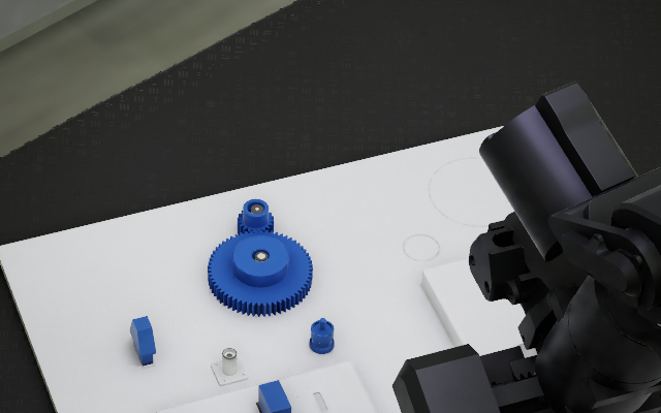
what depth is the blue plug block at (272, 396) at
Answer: 4.1 feet, roughly.
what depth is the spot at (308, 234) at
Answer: 4.6 feet, roughly.
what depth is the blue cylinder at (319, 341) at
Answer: 4.3 feet, roughly.
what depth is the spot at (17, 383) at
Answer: 4.3 feet, roughly.
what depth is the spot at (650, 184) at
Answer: 3.3 feet, roughly.
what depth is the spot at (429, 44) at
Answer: 5.0 feet, roughly.
